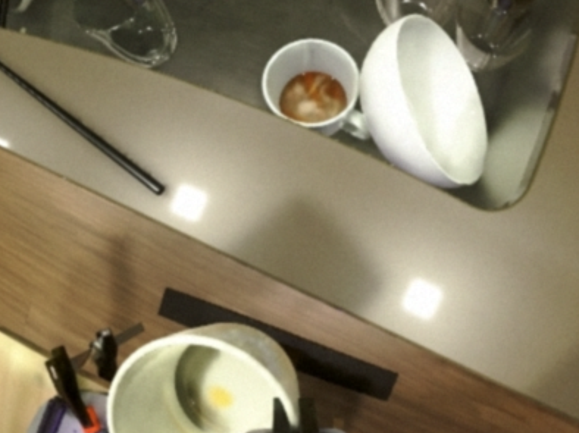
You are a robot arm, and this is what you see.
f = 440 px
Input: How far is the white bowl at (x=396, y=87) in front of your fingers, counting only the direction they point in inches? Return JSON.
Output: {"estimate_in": 5.2}
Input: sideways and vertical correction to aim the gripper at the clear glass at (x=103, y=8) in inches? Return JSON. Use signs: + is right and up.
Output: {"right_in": -7.7, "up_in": 12.2}
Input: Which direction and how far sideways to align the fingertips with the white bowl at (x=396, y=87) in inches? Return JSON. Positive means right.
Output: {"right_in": 3.1}
